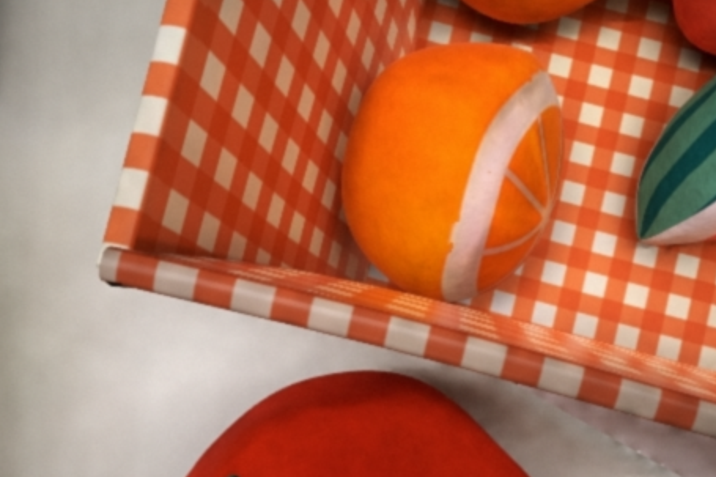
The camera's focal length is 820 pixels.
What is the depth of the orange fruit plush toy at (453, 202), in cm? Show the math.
Real span ≈ 5.2 cm
Edges: (453, 42), (453, 302)
Apparent span = 302 − 42 = 260 px
Depth = focal length × real span / apparent span = 820 × 5.2 / 260 = 16.4 cm
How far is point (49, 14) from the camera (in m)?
0.219
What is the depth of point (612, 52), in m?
0.213
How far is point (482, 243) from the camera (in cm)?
16.1
